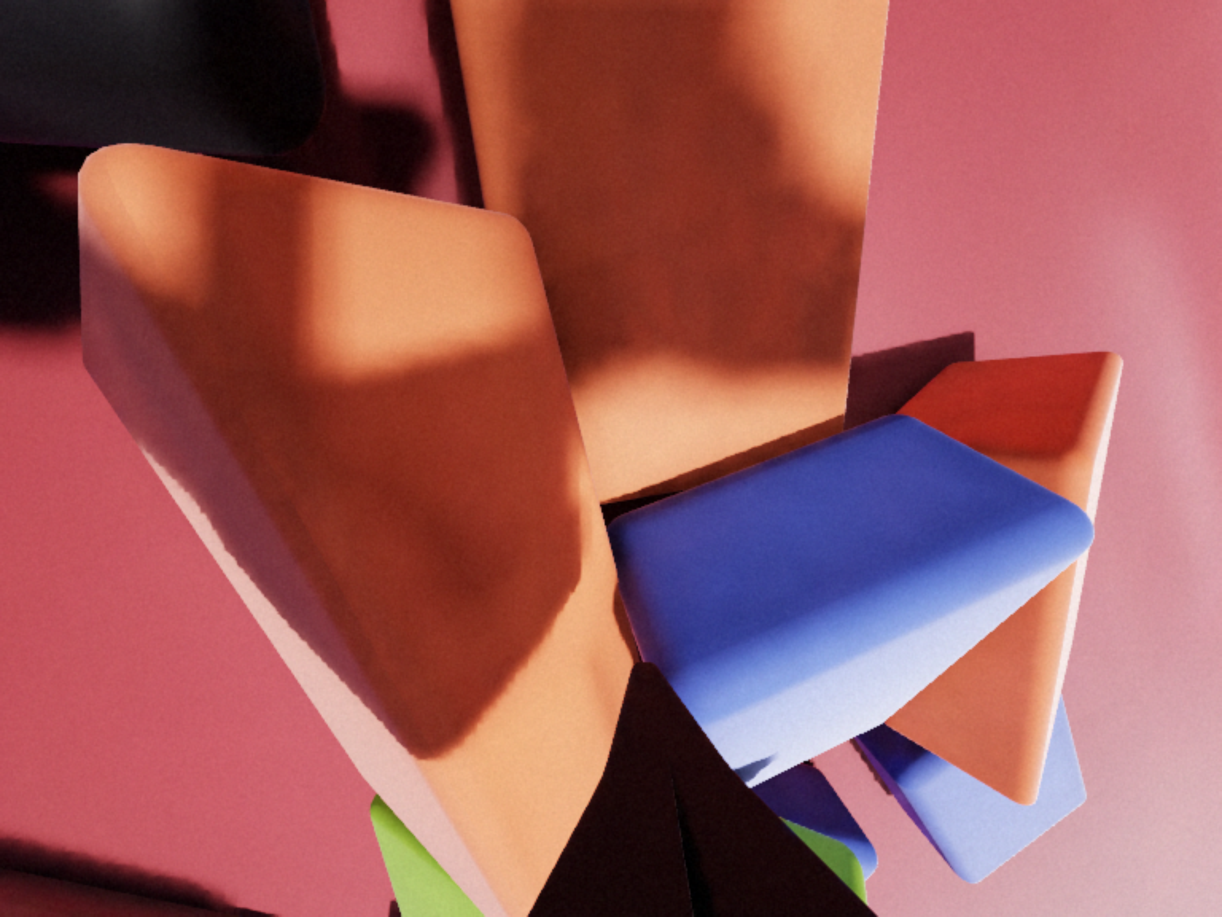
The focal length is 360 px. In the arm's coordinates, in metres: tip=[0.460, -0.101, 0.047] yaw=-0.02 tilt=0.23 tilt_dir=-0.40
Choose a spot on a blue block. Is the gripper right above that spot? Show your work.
Blue block: pixel (737, 586)
Spot straight below the gripper: (602, 566)
Gap right in the image ≈ 0.039 m
Gap up in the image ≈ -0.001 m
Image right, in the arm's axes = (cos(yaw), sin(yaw)) = (cos(-0.02), sin(-0.02)) = (1.000, -0.020)
Image up, in the arm's axes = (-sin(yaw), cos(yaw)) = (0.020, 1.000)
Move = gap right * image right + gap up * image up = 0.039 * (1.000, -0.020) + (-0.001) * (0.020, 1.000) = (0.039, -0.002) m
New position = tip + move = (0.460, -0.101) + (0.039, -0.002) = (0.499, -0.103) m
Distance to move = sqrt(0.039^2 + (-0.002)^2) = 0.039 m
Lined up (within 0.02 m)? 0.039 >= 0.02, so no
